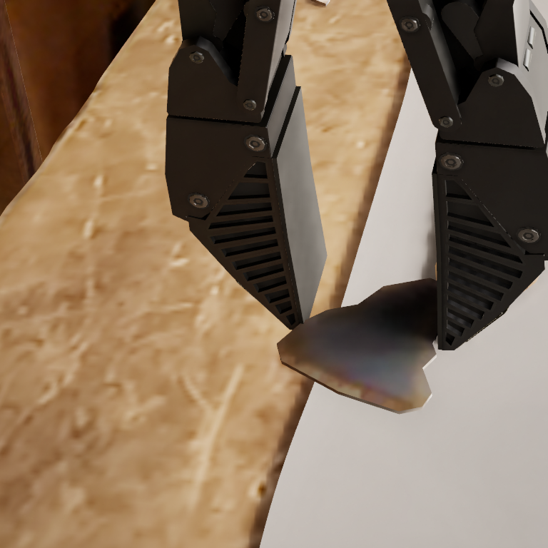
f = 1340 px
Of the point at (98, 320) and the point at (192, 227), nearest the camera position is the point at (192, 227).
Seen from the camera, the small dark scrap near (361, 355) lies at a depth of 0.344 metres.
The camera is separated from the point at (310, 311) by 0.359 metres.
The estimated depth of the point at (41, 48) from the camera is 1.186 metres.
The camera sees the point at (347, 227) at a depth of 0.455 metres.
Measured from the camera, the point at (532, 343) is 0.401 metres away.
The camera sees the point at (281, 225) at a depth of 0.325 metres.
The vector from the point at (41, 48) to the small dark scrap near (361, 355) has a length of 0.900 metres.
